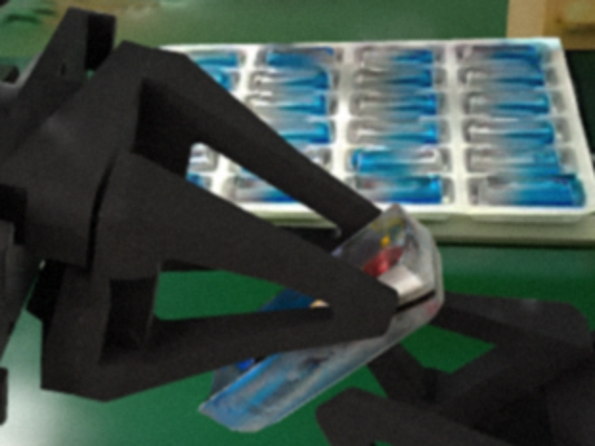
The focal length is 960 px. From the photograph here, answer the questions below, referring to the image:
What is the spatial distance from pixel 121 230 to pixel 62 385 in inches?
2.24

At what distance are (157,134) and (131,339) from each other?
54mm

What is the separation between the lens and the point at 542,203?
34.28 inches

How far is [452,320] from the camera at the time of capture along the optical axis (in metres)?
0.289

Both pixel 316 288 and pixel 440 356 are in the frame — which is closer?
pixel 316 288

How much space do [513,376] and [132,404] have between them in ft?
1.590

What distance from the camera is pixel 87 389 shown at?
23.9cm

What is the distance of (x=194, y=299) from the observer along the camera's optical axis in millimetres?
829

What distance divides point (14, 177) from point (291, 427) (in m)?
0.541

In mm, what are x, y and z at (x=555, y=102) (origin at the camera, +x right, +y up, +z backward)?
(263, 124, -1005)

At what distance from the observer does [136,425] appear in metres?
0.723

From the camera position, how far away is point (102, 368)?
0.768 feet

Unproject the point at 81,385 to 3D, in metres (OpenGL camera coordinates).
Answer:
(-0.054, -0.041, -0.238)

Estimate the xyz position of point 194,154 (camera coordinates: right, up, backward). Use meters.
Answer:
(-0.105, 0.070, -0.963)

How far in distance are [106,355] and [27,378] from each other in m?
0.565

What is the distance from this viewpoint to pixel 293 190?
0.841 ft

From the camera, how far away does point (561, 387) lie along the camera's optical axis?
302mm

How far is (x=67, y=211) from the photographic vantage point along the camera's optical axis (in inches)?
8.00

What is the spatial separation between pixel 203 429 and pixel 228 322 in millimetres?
491
